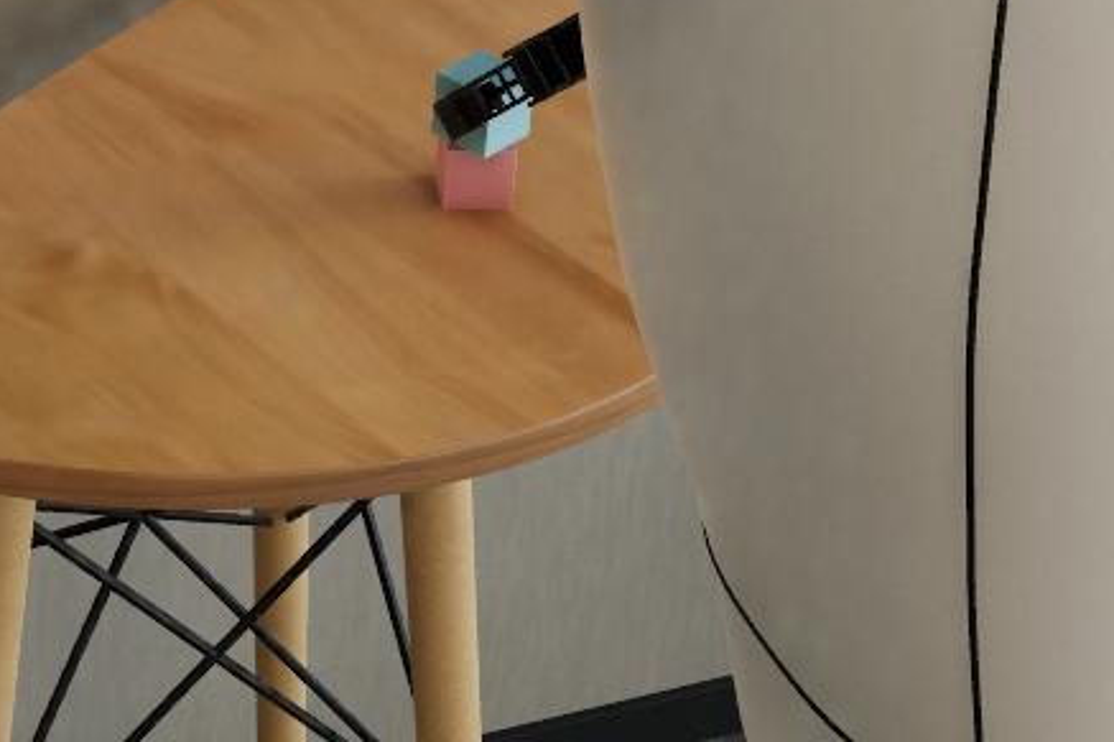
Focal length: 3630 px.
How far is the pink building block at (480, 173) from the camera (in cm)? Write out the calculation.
Physical size: about 3.5 cm
Edges: (435, 173), (514, 173)
Size in the image = 514 - 435 = 79 px
Distance from the camera = focal length * physical size / size in the image = 3630 * 3.5 / 79 = 160.8 cm
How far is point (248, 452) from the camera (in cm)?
139.7
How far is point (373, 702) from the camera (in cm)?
232.1
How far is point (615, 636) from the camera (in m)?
2.381
